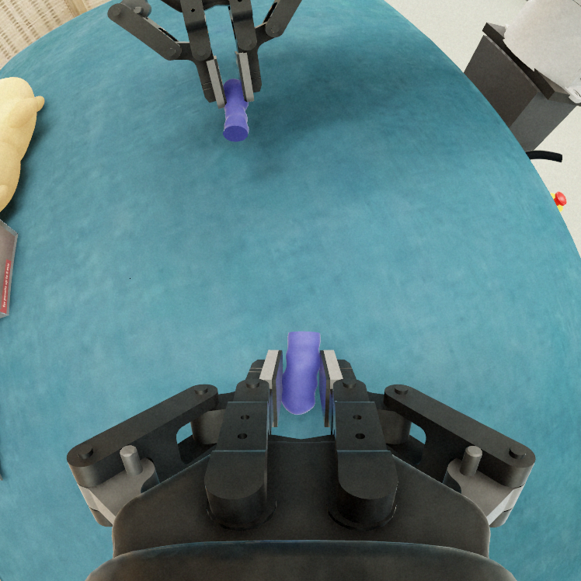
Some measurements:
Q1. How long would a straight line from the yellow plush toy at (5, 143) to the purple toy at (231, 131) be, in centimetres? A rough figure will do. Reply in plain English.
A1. I'd say 26 centimeters.

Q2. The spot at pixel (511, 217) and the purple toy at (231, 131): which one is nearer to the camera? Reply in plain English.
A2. I'd say the purple toy at (231, 131).

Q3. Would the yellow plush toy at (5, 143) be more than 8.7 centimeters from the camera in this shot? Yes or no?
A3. yes

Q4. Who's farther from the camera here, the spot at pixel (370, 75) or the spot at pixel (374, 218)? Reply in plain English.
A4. The spot at pixel (370, 75).

